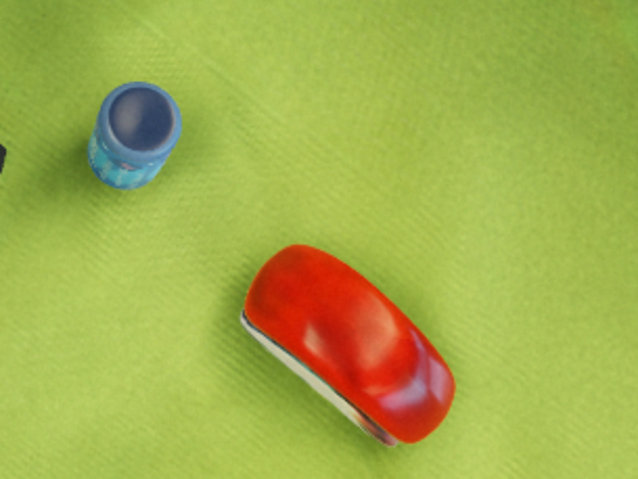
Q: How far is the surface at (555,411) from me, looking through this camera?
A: 33.2 centimetres
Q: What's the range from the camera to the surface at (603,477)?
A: 33.2 centimetres
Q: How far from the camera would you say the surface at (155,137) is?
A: 27.7 centimetres
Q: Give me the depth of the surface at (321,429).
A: 31.2 centimetres
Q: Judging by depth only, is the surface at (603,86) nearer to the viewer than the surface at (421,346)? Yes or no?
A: no
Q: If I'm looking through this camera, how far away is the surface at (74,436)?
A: 29.3 centimetres
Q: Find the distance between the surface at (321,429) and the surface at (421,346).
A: 4.0 centimetres
